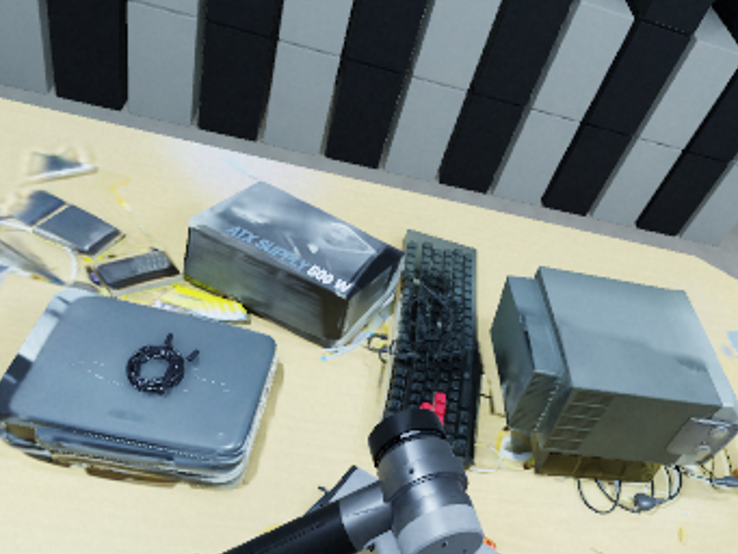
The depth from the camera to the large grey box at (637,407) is 0.836 metres.
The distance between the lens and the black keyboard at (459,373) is 1.026 metres.
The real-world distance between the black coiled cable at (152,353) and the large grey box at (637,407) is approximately 0.615 metres.
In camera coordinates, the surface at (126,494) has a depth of 0.857 metres.
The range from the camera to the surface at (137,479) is 0.870 metres.
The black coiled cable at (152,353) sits 0.901 metres from the camera.
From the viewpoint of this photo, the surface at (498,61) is 2.206 metres away.
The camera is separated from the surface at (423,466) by 0.417 metres.
